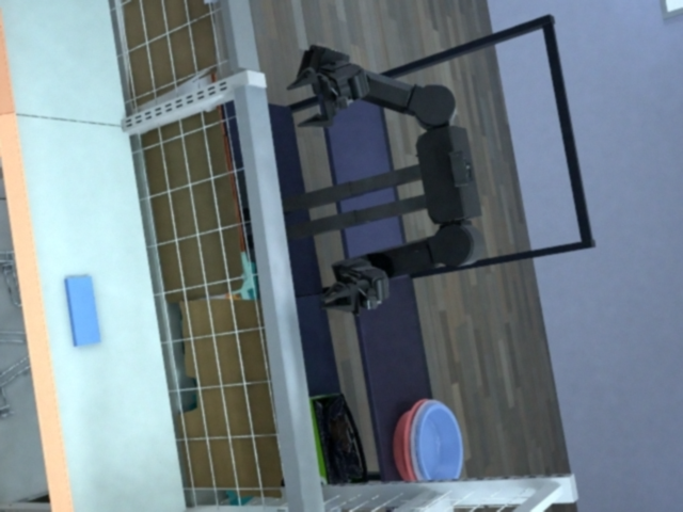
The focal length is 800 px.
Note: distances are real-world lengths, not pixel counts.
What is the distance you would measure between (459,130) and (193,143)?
32.77 inches

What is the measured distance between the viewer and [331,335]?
3.94 meters

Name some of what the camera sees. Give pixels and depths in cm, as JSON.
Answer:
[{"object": "pink basin", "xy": [401, 451], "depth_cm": 311.3}, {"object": "blue box", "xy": [83, 296], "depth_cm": 166.2}, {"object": "blue basin", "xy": [447, 461], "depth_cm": 330.6}]

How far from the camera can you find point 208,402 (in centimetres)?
178.0

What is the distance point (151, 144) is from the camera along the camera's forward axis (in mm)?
1860

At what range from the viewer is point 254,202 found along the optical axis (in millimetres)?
1620

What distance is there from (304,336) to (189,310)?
181.9 cm

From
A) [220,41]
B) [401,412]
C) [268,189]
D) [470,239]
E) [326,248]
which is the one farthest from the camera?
[326,248]

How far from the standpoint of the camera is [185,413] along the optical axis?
181.5 centimetres

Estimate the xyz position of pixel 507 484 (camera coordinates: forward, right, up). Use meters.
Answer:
(1.810, 0.375, -0.517)

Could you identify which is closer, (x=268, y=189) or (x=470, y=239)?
(x=268, y=189)

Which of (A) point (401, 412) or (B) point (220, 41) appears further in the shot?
(B) point (220, 41)

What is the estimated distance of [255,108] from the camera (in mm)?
1636

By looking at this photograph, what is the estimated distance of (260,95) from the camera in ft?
5.43

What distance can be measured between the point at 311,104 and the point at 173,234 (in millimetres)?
2078

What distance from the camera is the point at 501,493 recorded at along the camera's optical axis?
71.63 inches

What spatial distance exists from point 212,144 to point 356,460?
201.7 cm

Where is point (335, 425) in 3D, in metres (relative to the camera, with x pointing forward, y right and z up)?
(3.346, -0.025, -0.707)
